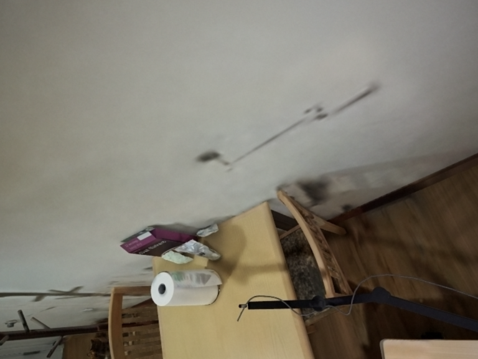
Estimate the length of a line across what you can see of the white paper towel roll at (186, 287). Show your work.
True span: about 14.6 cm
Edges: (185, 269), (187, 305)
Span in pixels = sqrt((187 - 185)^2 + (305 - 269)^2) = 36 px
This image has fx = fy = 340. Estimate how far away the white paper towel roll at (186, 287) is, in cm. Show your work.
Depth = focal length * true span / span in pixels = 340 * 14.6 / 36 = 137.9 cm
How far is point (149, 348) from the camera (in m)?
2.715
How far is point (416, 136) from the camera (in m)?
1.413
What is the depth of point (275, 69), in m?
0.884
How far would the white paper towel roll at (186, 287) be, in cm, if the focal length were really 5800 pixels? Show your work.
Depth = focal length * true span / span in pixels = 5800 * 14.6 / 36 = 2352.2 cm
